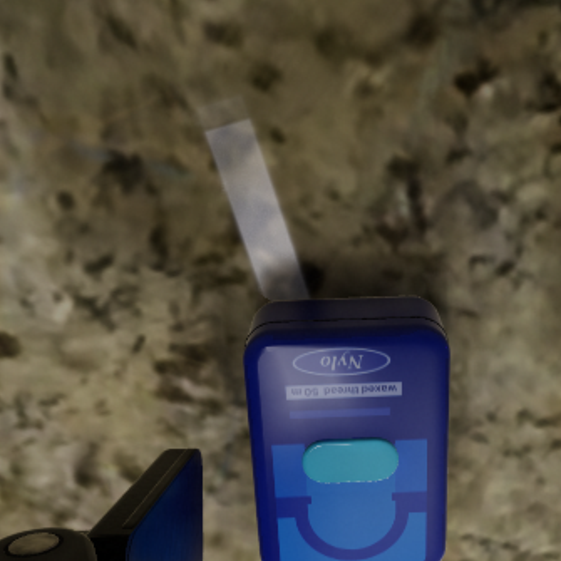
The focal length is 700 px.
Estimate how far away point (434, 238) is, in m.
0.141
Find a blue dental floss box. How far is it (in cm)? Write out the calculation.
Location: (360, 509)
Edge pixels: (249, 440), (448, 433)
Span in the image = √((448 - 249)² + (440 - 433)²) = 199 px
Real span ≈ 3.8 cm
Depth = focal length × real span / span in the image = 700 × 3.8 / 199 = 13.4 cm
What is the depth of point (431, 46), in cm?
12.9
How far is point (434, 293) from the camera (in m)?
0.145
